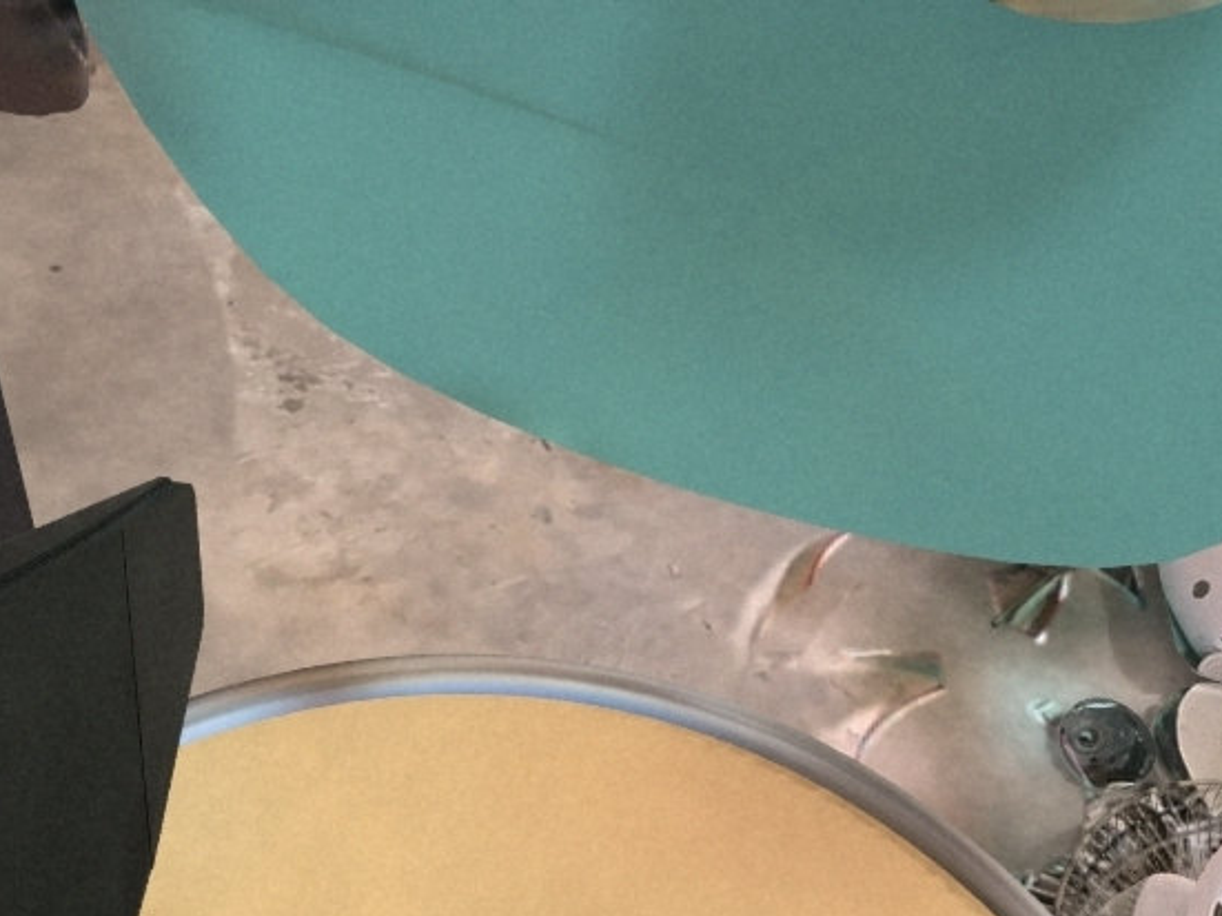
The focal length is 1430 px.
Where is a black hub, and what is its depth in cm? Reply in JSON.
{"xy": [1123, 752], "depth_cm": 111.2}
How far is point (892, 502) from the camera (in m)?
0.28
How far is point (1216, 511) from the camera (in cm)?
26.2
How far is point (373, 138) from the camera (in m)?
0.23
